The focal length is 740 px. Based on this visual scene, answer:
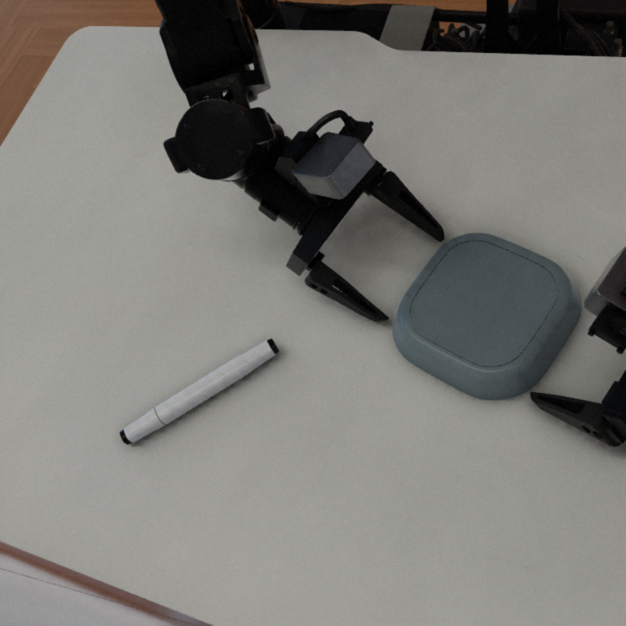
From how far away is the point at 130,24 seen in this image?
209.6cm

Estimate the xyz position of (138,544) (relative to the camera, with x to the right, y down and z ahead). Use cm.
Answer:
(-13.7, 18.2, 58.0)

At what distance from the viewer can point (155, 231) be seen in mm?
735

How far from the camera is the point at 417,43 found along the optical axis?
0.87 m

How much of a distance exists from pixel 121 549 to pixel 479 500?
281mm

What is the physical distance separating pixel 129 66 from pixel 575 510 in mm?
691

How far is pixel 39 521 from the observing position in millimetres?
615

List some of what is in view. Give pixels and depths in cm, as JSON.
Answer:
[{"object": "grey blue tray", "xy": [483, 301], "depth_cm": 57.0}, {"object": "white marker", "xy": [220, 381], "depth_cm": 61.3}]

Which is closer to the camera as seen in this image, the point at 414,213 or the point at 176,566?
the point at 176,566

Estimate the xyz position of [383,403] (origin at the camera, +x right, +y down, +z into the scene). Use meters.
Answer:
(0.055, 0.071, 0.579)

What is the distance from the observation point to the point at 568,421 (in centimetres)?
51.1

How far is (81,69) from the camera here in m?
0.90

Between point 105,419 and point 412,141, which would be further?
point 412,141

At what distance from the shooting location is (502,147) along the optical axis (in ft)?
2.18

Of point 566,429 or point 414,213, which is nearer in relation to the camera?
point 566,429

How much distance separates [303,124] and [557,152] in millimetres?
251

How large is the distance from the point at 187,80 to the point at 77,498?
354mm

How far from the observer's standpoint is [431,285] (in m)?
0.59
